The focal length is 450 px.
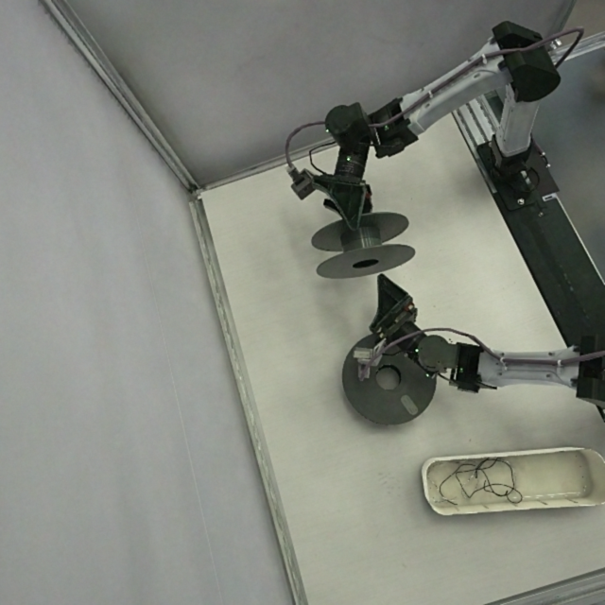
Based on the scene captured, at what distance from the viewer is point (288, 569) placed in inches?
38.43

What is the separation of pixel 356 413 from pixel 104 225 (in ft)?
2.16

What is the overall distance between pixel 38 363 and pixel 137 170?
0.60 meters

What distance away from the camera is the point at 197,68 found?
0.93 m

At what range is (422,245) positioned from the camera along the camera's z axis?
3.608 ft

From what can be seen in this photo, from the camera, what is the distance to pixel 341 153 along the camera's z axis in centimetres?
86.2

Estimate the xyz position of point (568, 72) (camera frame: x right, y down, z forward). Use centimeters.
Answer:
(69.6, -60.2, 116.6)

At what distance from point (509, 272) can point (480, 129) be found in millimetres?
405

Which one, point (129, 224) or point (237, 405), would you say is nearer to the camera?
point (129, 224)

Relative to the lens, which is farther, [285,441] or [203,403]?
[285,441]

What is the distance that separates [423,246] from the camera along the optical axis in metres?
1.10

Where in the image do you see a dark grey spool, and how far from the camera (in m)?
[364,242], 0.868 m

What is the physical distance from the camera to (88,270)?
1.923 ft

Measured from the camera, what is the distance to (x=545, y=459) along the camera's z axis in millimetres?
932

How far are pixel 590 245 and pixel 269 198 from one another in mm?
789

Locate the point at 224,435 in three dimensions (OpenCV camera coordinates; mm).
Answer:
(-157, 267, 898)

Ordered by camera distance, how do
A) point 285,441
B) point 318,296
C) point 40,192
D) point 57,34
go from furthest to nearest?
point 318,296 > point 285,441 > point 57,34 > point 40,192

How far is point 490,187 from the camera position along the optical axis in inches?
44.05
